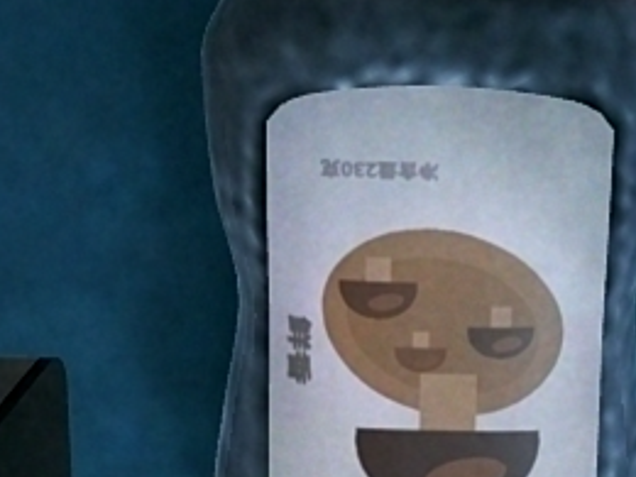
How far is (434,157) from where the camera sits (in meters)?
0.172

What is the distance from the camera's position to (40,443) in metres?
0.144

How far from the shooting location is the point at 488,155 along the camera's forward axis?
0.561ft

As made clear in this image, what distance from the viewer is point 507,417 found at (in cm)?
18.2

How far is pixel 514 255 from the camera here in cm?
17.5

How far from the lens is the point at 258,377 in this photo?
0.190 meters

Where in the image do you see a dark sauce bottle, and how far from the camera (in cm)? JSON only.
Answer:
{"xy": [480, 214], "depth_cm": 17.4}

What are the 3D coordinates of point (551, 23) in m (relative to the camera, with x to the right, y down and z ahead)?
(0.031, -0.028, 0.167)

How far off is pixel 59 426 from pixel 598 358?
2.95 inches

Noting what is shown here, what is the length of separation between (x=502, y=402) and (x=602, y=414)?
0.015 m

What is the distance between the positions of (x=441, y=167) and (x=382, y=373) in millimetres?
31

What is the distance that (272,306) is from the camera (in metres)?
0.185

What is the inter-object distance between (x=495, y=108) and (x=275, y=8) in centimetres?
3.2

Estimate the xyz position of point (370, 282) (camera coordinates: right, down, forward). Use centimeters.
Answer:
(0.7, 0.6, 17.8)

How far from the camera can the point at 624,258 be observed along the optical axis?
179 mm
